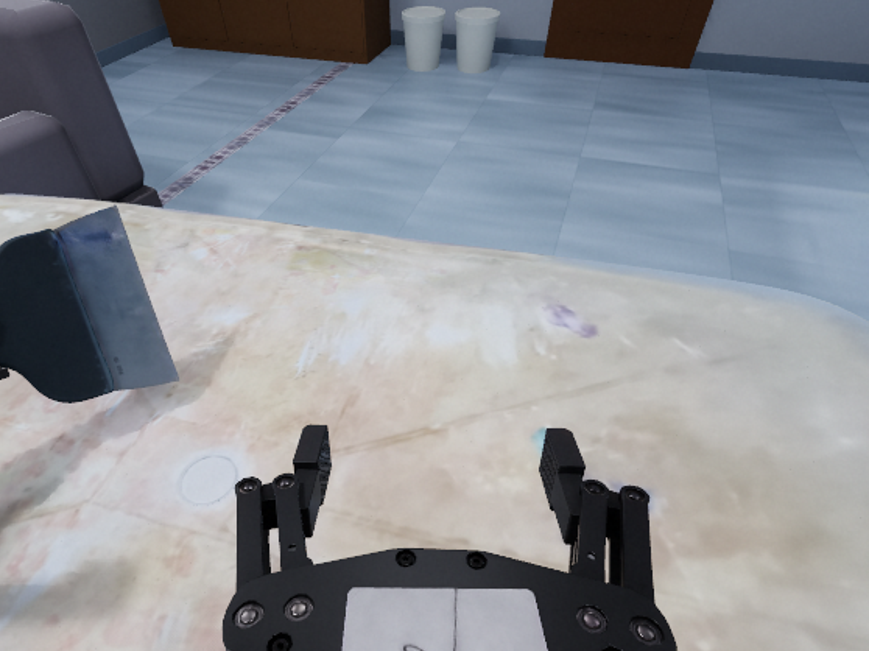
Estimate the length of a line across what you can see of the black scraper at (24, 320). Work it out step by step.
Physical size: about 12.9 cm
Endpoints: (0, 244), (50, 398)
Apparent size = sqrt((50 - 0)^2 + (398 - 244)^2) = 162 px
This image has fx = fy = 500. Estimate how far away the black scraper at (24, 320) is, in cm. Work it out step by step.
Distance = focal length * physical size / apparent size = 500 * 12.9 / 162 = 39.8 cm
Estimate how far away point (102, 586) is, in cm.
38.1
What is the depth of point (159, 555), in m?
0.396
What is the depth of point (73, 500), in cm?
43.0
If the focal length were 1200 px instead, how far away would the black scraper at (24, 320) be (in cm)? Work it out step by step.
Distance = focal length * physical size / apparent size = 1200 * 12.9 / 162 = 95.6 cm
